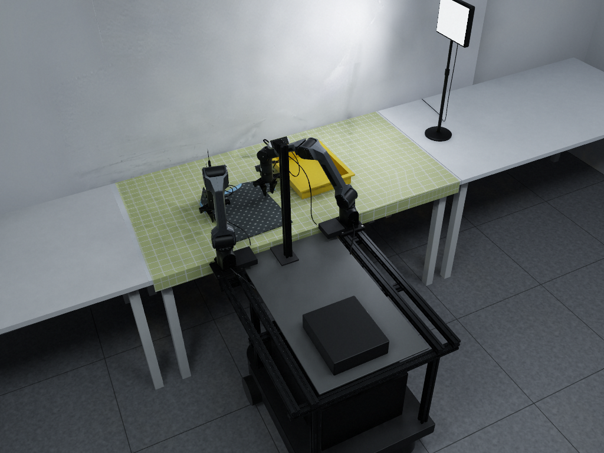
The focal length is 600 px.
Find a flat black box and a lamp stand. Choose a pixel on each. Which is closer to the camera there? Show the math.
Flat black box: pixel (350, 341), depth ≈ 218.5 cm
Lamp stand: pixel (453, 28), depth ≈ 296.4 cm
Compare the depths: 218.5 < 296.4
Closer: flat black box
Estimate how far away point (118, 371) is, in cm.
307.0
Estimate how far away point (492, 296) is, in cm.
342.8
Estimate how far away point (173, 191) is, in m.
2.999
